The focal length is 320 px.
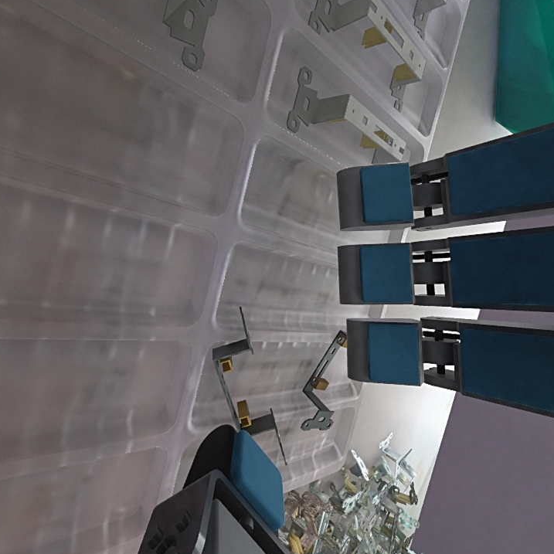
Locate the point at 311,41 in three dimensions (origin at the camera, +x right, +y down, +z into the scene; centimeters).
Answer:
(1.6, -11.8, 15.5)

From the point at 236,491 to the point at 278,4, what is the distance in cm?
18.5

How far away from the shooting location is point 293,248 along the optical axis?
181 millimetres

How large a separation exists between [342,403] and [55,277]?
0.215m

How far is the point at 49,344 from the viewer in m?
0.117

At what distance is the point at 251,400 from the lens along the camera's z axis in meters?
0.201

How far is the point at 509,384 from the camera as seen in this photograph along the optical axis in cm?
11.6

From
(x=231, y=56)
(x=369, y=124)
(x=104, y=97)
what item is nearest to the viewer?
(x=104, y=97)

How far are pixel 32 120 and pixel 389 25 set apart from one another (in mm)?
183

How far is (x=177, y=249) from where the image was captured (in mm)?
143

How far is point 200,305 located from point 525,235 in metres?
0.124

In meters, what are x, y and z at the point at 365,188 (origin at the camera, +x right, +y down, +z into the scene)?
(0.034, -0.035, 0.128)

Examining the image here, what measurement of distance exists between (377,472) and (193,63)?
50.1 cm

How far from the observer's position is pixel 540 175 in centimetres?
10.6

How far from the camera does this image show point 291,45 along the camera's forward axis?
156 mm

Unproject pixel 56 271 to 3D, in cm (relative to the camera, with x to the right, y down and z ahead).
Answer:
(-8.2, -0.2, 11.2)

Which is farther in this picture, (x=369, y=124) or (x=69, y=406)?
(x=369, y=124)

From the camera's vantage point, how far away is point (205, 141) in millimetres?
140

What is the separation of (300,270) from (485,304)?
10.2 centimetres

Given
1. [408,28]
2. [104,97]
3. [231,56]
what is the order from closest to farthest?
[104,97] < [231,56] < [408,28]

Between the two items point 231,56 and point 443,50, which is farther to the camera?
point 443,50

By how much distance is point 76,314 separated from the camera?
117 millimetres

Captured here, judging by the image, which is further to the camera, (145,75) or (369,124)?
(369,124)
